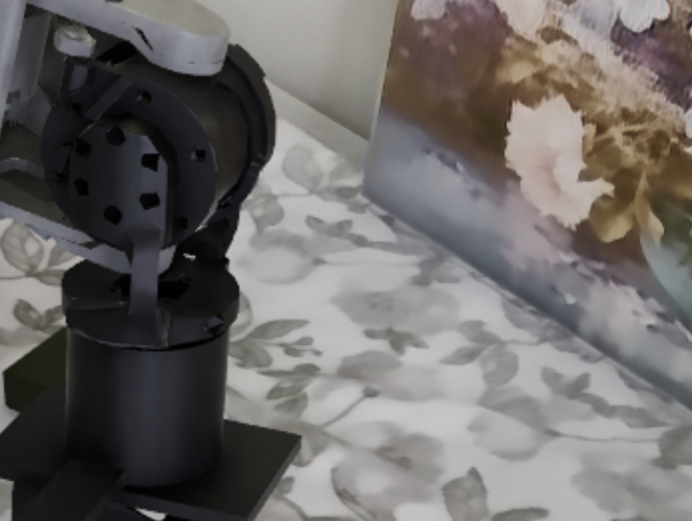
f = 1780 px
distance camera the point at (x=18, y=484)
[centimeters] Don't use digits.

sixty-four centimetres

distance camera the point at (x=180, y=372)
[centimeters] Don't use digits.

sixty-two centimetres

distance camera the point at (x=148, y=60)
[centimeters] Don't use digits.

sixty centimetres

distance camera the point at (x=92, y=406)
[centimeters] Don't use digits.

sixty-three centimetres

